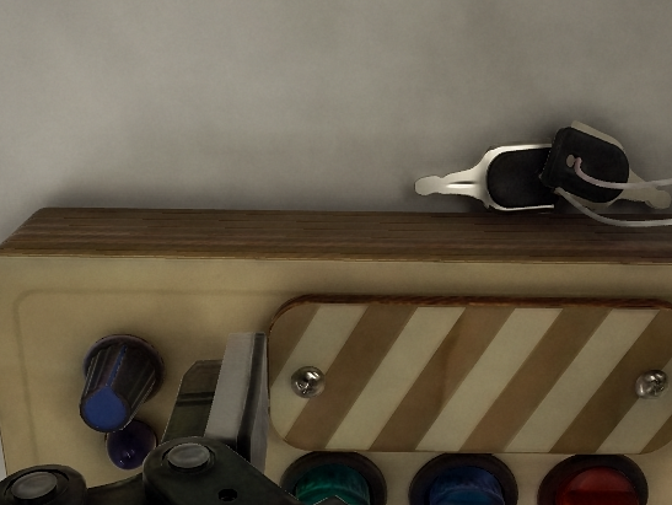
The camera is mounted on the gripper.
The camera is separated from the point at (603, 33) by 17.6 cm.
The depth at the point at (628, 350) is 16.2 cm.
The depth of the point at (638, 80) is 18.0 cm.
In this image, the depth of the point at (412, 157) is roughly 18.5 cm.
The camera's distance to the point at (159, 155) comes out to 18.3 cm.
The direct distance between the point at (498, 134) and the point at (371, 226) works out to 3.5 cm.
